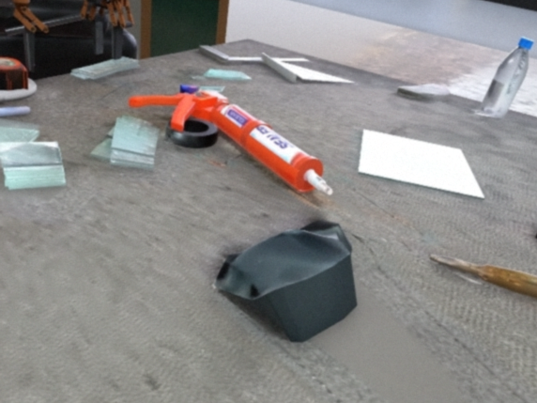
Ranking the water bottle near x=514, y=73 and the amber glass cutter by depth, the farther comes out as the water bottle.
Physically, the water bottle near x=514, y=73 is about 17.2 centimeters in length.
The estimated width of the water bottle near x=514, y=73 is 6.7 centimeters.
